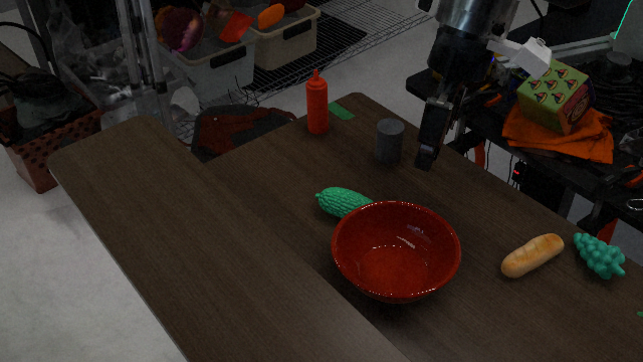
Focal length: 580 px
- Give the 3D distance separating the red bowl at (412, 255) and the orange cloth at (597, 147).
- About 36.9 cm, straight-line.
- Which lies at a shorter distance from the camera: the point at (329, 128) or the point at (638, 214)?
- The point at (638, 214) is closer to the camera.
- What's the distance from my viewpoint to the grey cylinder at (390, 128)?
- I'd say 89.2 cm.
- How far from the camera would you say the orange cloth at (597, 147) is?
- Depth: 90.8 cm.
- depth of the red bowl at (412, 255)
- The camera is 77.4 cm from the red bowl at (412, 255).
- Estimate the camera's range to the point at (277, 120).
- Depth: 200.5 cm.
